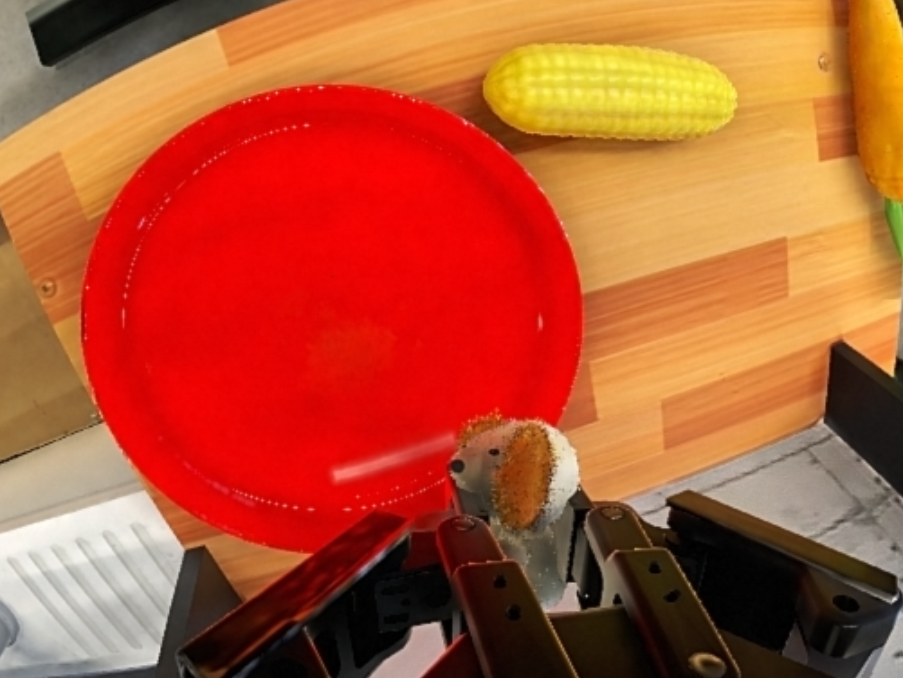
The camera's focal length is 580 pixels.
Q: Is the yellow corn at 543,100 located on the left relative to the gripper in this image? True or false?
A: false
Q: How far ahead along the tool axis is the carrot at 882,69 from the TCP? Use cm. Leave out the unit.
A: 2.2
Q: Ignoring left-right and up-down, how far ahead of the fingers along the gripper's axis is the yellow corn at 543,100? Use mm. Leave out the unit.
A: 14
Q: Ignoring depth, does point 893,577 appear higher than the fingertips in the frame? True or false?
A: false
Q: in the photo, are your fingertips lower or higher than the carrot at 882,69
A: lower
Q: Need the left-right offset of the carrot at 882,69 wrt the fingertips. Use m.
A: right: 0.164
